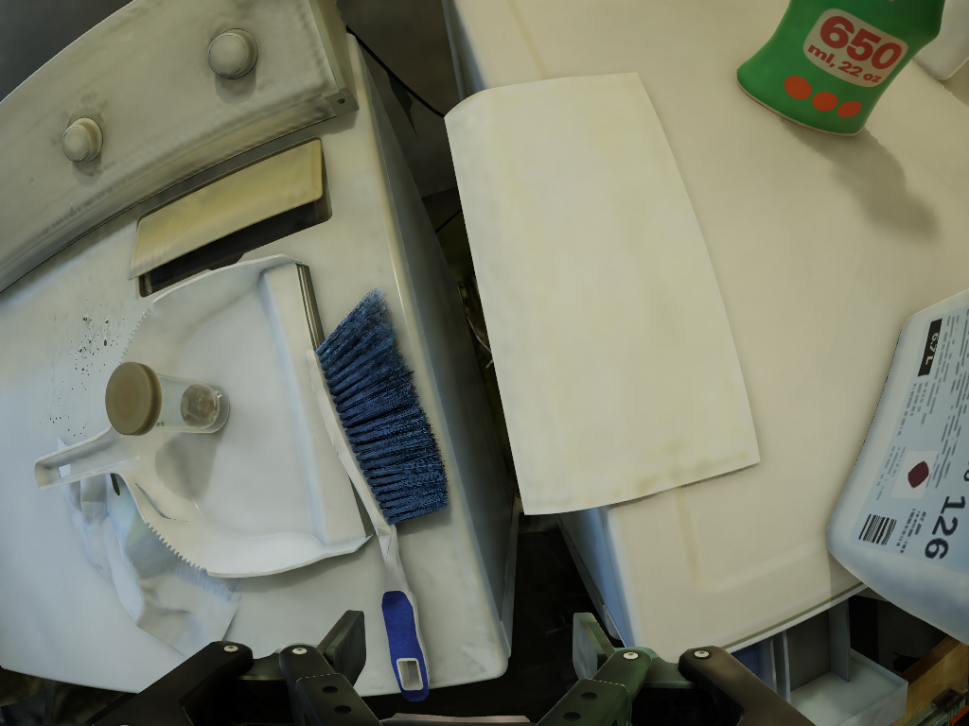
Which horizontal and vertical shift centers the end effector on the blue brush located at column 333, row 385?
left: 104 mm, then up: 106 mm
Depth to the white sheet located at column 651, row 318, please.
~280 mm
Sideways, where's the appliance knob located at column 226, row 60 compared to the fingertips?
left: 210 mm
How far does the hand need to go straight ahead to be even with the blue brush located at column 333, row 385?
~171 mm
